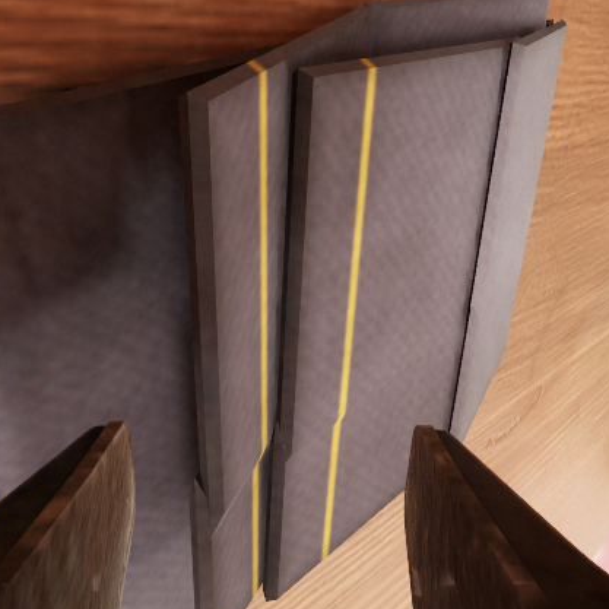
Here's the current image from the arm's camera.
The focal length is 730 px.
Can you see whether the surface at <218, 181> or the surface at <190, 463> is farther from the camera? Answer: That's the surface at <190, 463>.
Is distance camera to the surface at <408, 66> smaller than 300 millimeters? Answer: Yes.
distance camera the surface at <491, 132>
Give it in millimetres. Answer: Roughly 160 millimeters from the viewpoint.
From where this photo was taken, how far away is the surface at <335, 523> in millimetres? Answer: Approximately 162 millimeters.
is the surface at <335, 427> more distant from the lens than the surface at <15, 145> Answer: Yes.
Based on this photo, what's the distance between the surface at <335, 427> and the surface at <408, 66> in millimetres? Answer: The distance is about 71 millimeters.
